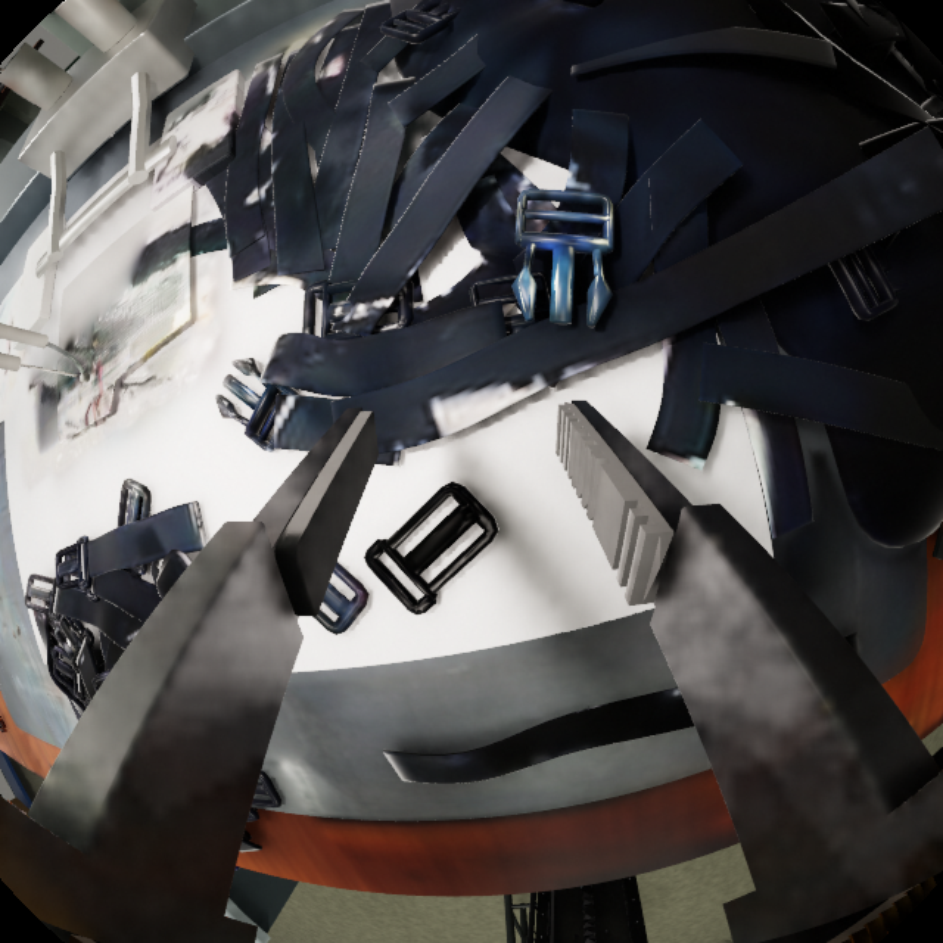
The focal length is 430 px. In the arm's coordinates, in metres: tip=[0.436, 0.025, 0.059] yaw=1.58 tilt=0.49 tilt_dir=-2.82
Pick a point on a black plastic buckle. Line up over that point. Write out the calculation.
Black plastic buckle: at (420, 553)
Where the gripper would land: (487, 442)
Offset right in the picture ~ -0.022 m
Offset up in the picture ~ -0.036 m
Picture right, in the arm's axes = (cos(yaw), sin(yaw)) = (cos(1.58), sin(1.58)) = (-0.009, 1.000)
Picture up, in the arm's axes = (-sin(yaw), cos(yaw)) = (-1.000, -0.009)
Move = offset right * picture right + offset up * picture up = -0.022 * (-0.009, 1.000) + (-0.036) * (-1.000, -0.009) = (0.036, -0.022) m
Goal = tip + move = (0.436, 0.025) + (0.036, -0.022) = (0.472, 0.003) m
Distance to move = sqrt(0.036**2 + (-0.022)**2) = 0.042 m
Already lined up (within 0.02 m)? 0.042 >= 0.02, so no
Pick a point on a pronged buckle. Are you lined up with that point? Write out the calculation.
Pronged buckle: at (596, 304)
Where the gripper would land: (487, 442)
Offset right in the picture ~ 0.036 m
Offset up in the picture ~ 0.038 m
Picture right, in the arm's axes = (cos(yaw), sin(yaw)) = (cos(1.58), sin(1.58)) = (-0.009, 1.000)
Picture up, in the arm's axes = (-sin(yaw), cos(yaw)) = (-1.000, -0.009)
Move = offset right * picture right + offset up * picture up = 0.036 * (-0.009, 1.000) + 0.038 * (-1.000, -0.009) = (-0.038, 0.036) m
Goal = tip + move = (0.436, 0.025) + (-0.038, 0.036) = (0.398, 0.061) m
Distance to move = sqrt((-0.038)**2 + 0.036**2) = 0.052 m
Lined up (within 0.02 m)? 0.052 >= 0.02, so no
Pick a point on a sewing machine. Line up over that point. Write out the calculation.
Sewing machine: at (202, 130)
Where the gripper would land: (487, 442)
Offset right in the picture ~ -0.150 m
Offset up in the picture ~ 0.187 m
Picture right, in the arm's axes = (cos(yaw), sin(yaw)) = (cos(1.58), sin(1.58)) = (-0.009, 1.000)
Picture up, in the arm's axes = (-sin(yaw), cos(yaw)) = (-1.000, -0.009)
Move = offset right * picture right + offset up * picture up = -0.150 * (-0.009, 1.000) + 0.187 * (-1.000, -0.009) = (-0.186, -0.152) m
Goal = tip + move = (0.436, 0.025) + (-0.186, -0.152) = (0.250, -0.127) m
Distance to move = sqrt((-0.186)**2 + (-0.152)**2) = 0.240 m
Already lined up (within 0.02 m)? 0.240 >= 0.02, so no
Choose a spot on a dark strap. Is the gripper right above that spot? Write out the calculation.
Dark strap: at (370, 373)
Where the gripper would land: (487, 442)
Offset right in the picture ~ -0.038 m
Offset up in the picture ~ 0.025 m
Picture right, in the arm's axes = (cos(yaw), sin(yaw)) = (cos(1.58), sin(1.58)) = (-0.009, 1.000)
Picture up, in the arm's axes = (-sin(yaw), cos(yaw)) = (-1.000, -0.009)
Move = offset right * picture right + offset up * picture up = -0.038 * (-0.009, 1.000) + 0.025 * (-1.000, -0.009) = (-0.025, -0.038) m
Goal = tip + move = (0.436, 0.025) + (-0.025, -0.038) = (0.411, -0.013) m
Distance to move = sqrt((-0.025)**2 + (-0.038)**2) = 0.045 m
Lined up (within 0.02 m)? 0.045 >= 0.02, so no
